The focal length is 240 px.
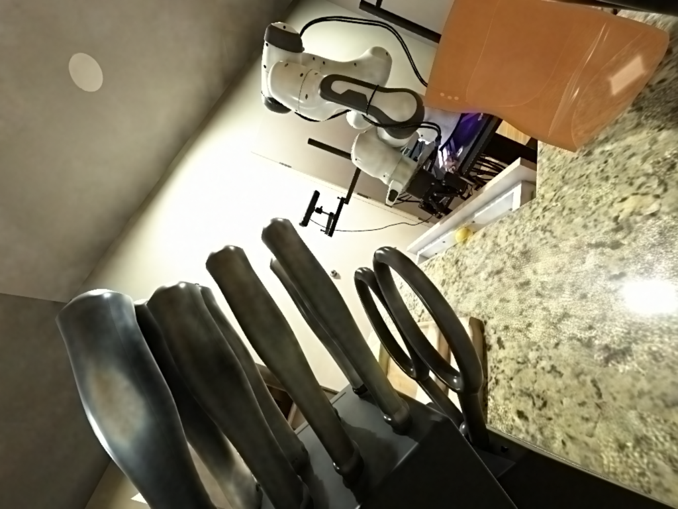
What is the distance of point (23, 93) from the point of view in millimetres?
1078

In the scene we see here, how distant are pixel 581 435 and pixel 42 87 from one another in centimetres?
203.4

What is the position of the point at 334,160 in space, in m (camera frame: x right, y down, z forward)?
(-0.040, -0.868, 2.259)

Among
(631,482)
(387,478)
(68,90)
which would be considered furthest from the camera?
(68,90)

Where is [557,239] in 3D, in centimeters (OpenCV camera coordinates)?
(23.0, -1.6, 25.6)

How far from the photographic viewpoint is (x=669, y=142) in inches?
7.56

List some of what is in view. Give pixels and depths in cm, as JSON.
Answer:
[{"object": "kitchen scissors", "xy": [417, 368], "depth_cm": 15.4}, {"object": "knife", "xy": [100, 334], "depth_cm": 9.3}]

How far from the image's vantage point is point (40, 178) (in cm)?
124.7

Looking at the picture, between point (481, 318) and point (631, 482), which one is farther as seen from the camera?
point (481, 318)

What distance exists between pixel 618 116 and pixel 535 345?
24.1cm

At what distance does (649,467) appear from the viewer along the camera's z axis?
0.143 m

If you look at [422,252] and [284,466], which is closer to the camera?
[284,466]

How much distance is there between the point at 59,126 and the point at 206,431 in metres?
1.912

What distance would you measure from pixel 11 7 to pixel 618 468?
6.590 feet

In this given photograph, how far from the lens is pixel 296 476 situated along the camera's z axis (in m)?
0.101

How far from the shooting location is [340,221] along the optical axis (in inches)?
85.85

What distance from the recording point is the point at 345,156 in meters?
1.224

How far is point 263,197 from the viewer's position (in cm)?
212.3
